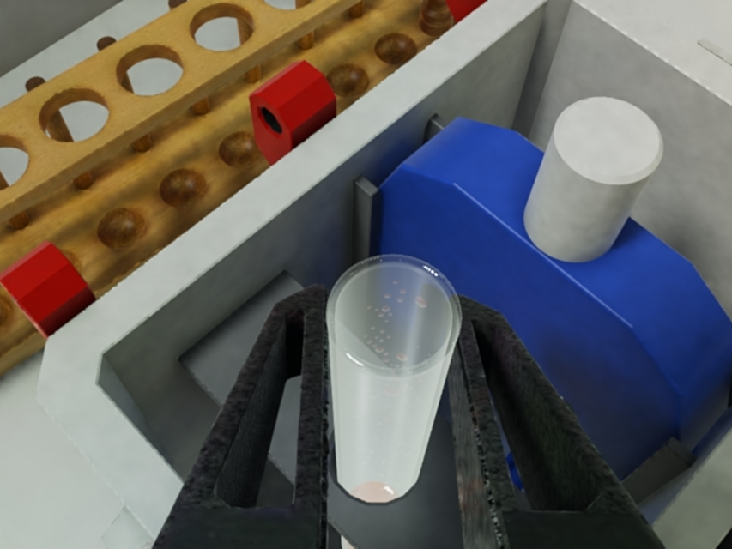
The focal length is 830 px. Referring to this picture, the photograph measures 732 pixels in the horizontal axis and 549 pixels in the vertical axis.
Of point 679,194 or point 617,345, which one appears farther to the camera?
point 679,194

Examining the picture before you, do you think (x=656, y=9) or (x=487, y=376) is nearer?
(x=487, y=376)

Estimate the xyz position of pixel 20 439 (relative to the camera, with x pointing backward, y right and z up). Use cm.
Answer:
(-30.0, -12.6, -6.0)

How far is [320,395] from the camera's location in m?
0.100

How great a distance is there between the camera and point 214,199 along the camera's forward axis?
0.336 meters

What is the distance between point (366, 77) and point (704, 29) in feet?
0.557

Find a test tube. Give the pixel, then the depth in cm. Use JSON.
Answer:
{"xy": [372, 328], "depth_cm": 13.3}

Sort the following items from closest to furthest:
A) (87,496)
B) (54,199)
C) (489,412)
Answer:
(489,412)
(87,496)
(54,199)

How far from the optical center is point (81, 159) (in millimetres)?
256

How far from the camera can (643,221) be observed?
237mm

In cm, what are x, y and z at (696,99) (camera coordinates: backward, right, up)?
(-19.5, 7.7, 4.1)

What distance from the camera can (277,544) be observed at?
7.6 cm

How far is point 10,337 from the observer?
0.305 m

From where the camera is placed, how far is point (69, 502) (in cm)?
29.0

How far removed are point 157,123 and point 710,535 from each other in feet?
0.662

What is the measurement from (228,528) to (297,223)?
0.110 metres

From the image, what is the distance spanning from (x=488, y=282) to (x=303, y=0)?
21.2 cm

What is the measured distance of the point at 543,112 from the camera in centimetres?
23.8
